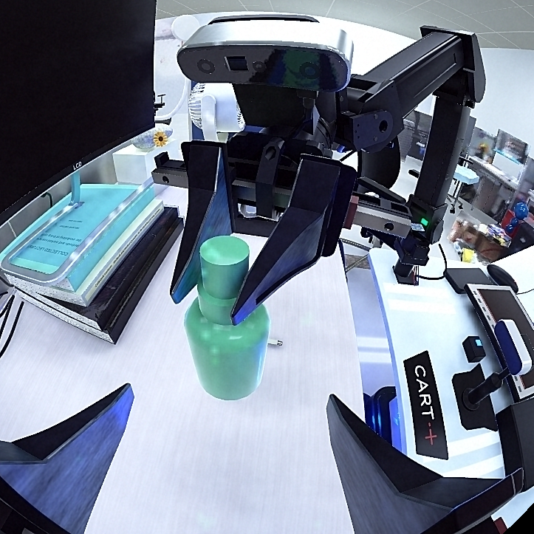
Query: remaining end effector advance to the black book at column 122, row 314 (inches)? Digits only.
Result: 8.2
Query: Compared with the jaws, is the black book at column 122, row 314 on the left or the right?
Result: left
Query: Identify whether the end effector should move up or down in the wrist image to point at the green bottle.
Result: up
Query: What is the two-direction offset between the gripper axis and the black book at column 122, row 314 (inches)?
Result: left: 6.6, down: 2.9
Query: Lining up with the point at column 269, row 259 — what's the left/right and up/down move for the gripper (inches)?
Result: right: 0.7, up: 2.3
